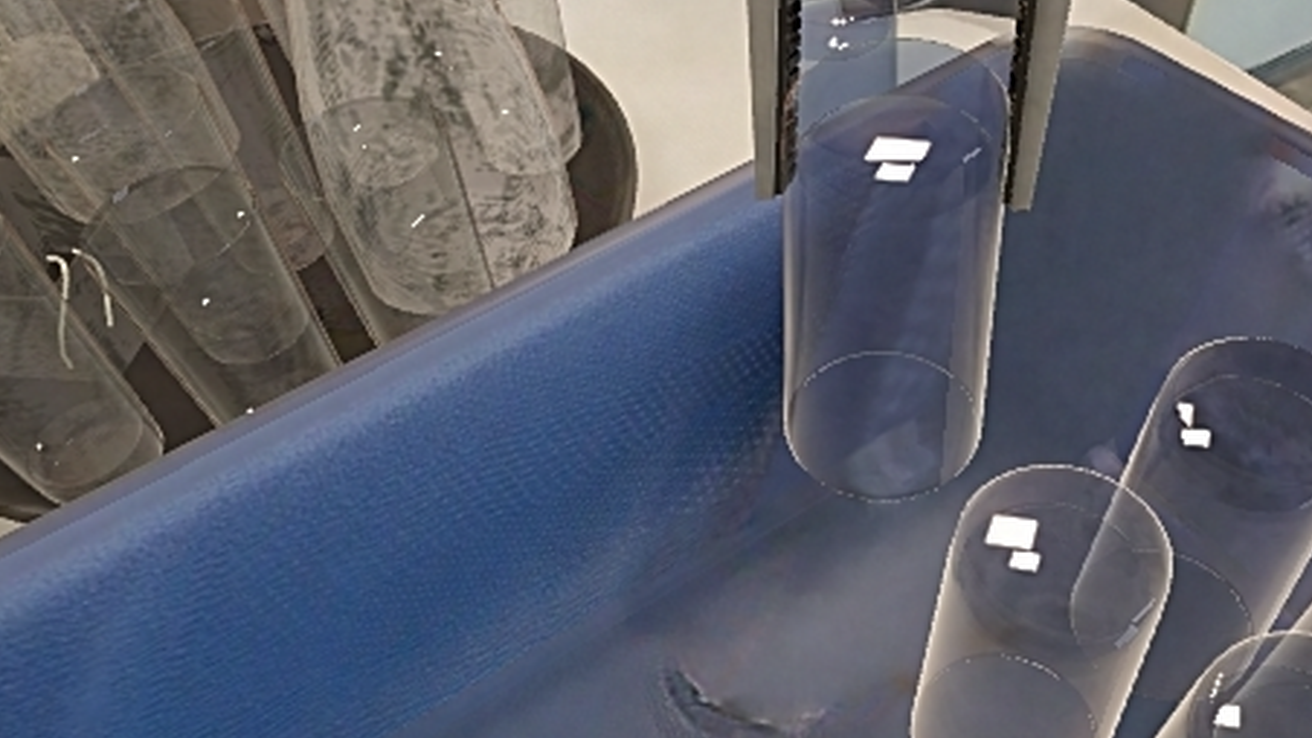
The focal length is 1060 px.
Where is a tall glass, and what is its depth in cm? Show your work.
Pixel: (428, 271)
Opposite edges: (319, 244), (461, 173)
Apparent size = sqrt((461 - 319)^2 + (244 - 173)^2) = 159 px
True size ≈ 5.9 cm
Depth = focal length * true size / apparent size = 1060 * 5.9 / 159 = 39.3 cm
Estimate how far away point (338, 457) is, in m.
0.310
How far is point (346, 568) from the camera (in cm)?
33.2
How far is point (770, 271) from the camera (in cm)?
36.0
